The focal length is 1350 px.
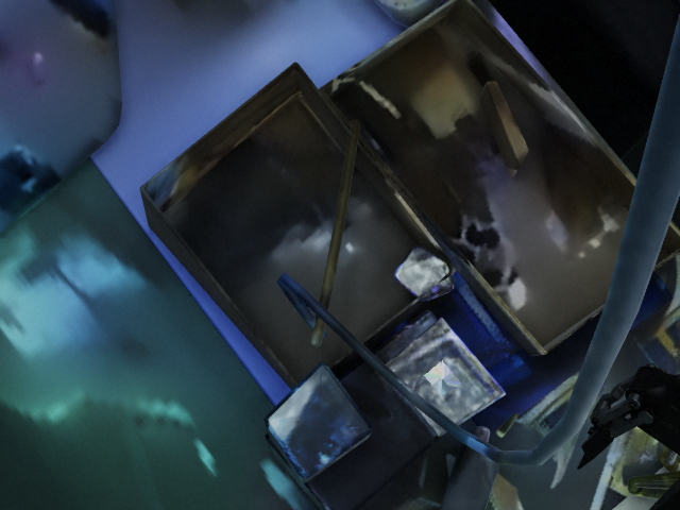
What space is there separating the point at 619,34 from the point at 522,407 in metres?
0.523

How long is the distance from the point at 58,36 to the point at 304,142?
23.7cm

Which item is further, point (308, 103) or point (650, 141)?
point (308, 103)

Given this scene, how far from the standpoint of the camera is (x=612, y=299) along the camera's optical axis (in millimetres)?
343

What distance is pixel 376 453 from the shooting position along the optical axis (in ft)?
3.433

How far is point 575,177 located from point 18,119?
1.620 feet

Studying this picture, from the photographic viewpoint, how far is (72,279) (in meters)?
1.171

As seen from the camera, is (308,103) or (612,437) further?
(308,103)

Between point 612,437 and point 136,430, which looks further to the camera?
point 136,430

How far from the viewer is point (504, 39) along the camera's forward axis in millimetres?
1173

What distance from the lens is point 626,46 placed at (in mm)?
1487

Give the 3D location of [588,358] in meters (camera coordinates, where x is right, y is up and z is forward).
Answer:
(0.078, -0.032, 0.421)

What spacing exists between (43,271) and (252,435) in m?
0.232

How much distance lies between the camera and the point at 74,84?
118.5cm

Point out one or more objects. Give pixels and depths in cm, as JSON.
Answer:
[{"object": "small dark blue box", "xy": [324, 438], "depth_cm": 100.3}, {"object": "thin brown block", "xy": [497, 123], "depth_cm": 118.1}]

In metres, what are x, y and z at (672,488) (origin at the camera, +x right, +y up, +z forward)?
(0.240, -0.169, 0.974)

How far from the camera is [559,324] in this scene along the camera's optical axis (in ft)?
3.848

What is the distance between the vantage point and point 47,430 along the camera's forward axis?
3.749ft
